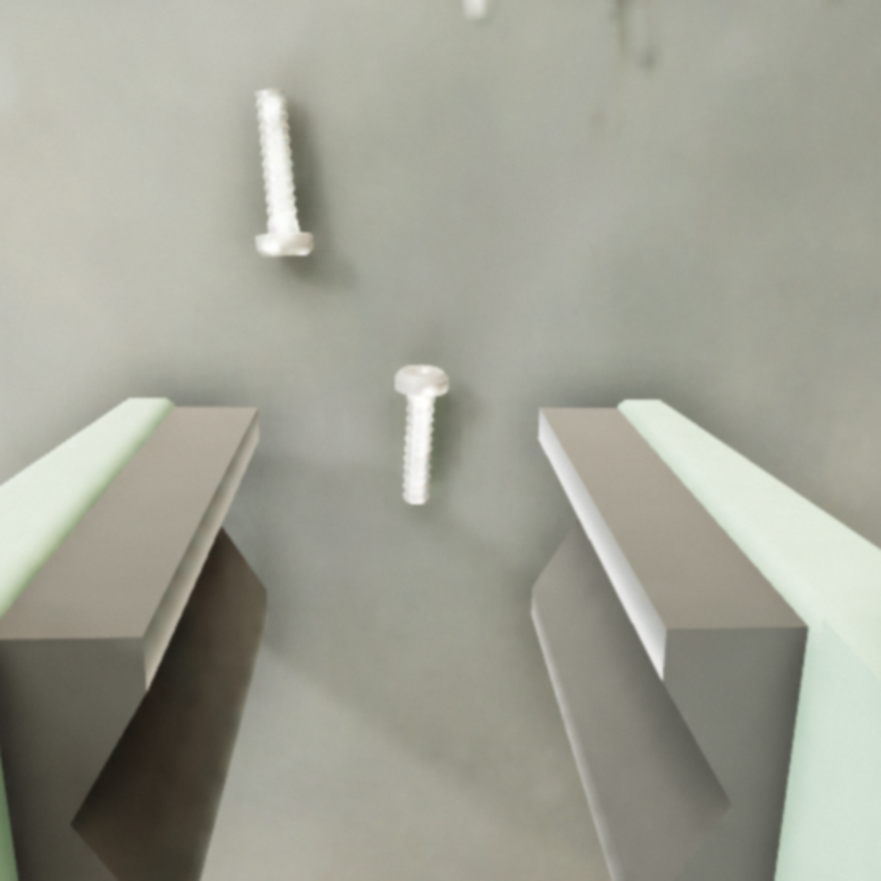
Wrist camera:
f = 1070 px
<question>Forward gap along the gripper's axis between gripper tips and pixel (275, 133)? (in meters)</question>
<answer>Roughly 0.008 meters</answer>
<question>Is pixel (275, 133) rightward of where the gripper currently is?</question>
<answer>No</answer>
